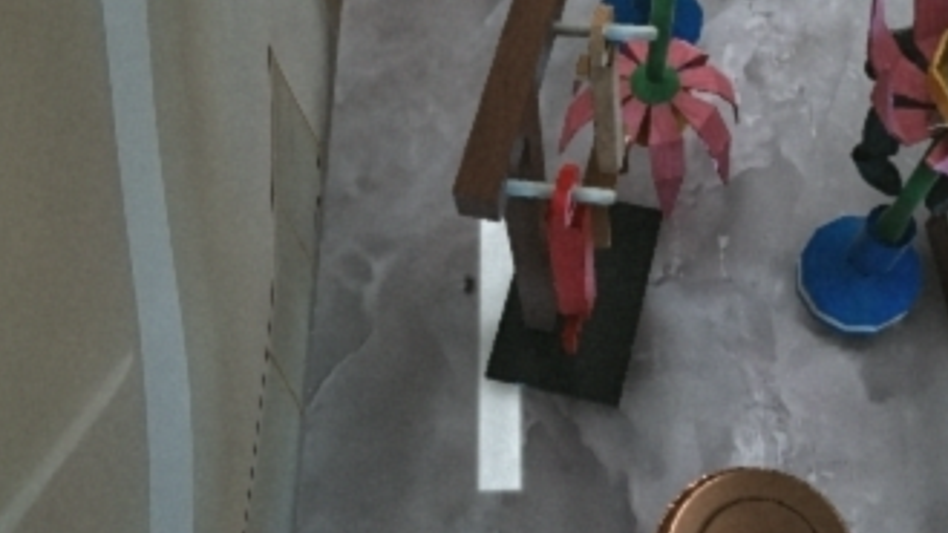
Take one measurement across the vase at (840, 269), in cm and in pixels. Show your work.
True span ≈ 8.7 cm
Edge pixels: (796, 269), (922, 269)
Apparent span = 922 - 796 = 126 px
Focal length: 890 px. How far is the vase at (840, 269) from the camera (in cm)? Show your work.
Depth = focal length × true span / apparent span = 890 × 8.7 / 126 = 61.5 cm
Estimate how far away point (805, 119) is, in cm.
71.3
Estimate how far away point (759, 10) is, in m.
0.75
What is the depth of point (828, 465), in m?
0.62
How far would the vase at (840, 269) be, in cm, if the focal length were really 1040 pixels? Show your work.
Depth = focal length × true span / apparent span = 1040 × 8.7 / 126 = 71.8 cm
